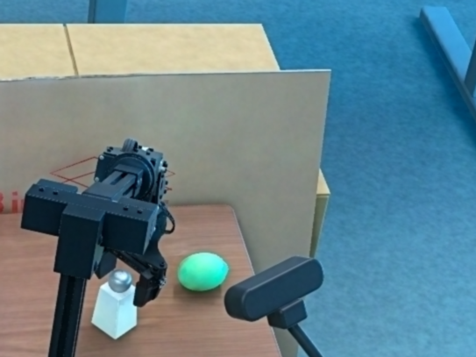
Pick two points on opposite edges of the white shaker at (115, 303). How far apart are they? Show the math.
Actual span ≈ 4.5 cm
Edges: (97, 299), (136, 308)
Span in the image = √((136 - 97)² + (308 - 299)²) = 40 px
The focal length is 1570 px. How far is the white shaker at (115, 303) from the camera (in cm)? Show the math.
Distance = focal length · actual span / span in the image = 1570 · 4.5 / 40 = 176.6 cm
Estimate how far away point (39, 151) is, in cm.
181.2
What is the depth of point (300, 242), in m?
1.97
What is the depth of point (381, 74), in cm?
343.3
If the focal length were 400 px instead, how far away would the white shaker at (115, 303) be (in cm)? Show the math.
Distance = focal length · actual span / span in the image = 400 · 4.5 / 40 = 45.0 cm
